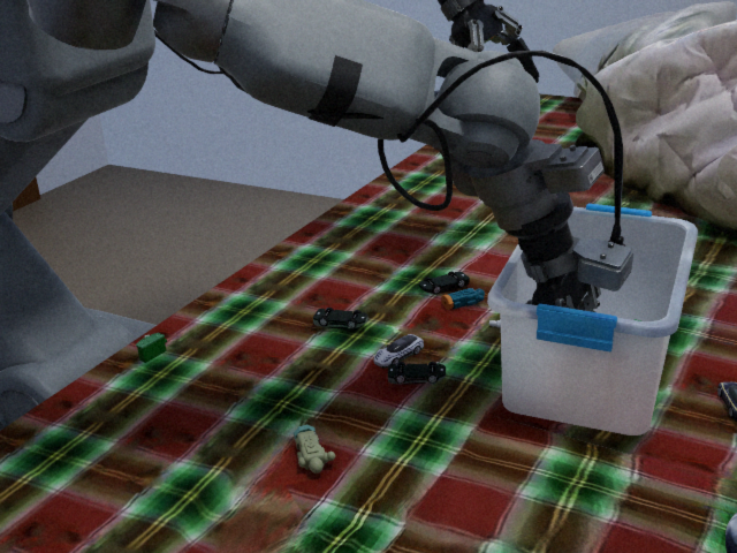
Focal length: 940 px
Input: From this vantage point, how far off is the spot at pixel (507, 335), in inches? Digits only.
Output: 35.9
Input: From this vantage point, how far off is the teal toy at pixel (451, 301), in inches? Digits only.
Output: 45.0
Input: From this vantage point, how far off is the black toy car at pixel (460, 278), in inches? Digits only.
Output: 46.8
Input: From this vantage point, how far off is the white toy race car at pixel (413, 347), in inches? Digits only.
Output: 41.6
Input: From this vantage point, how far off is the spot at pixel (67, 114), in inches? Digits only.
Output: 45.2
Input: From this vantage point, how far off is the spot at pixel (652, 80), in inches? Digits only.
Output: 55.4
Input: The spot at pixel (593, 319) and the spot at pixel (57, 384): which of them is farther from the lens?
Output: spot at pixel (57, 384)
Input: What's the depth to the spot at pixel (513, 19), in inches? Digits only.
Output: 47.1
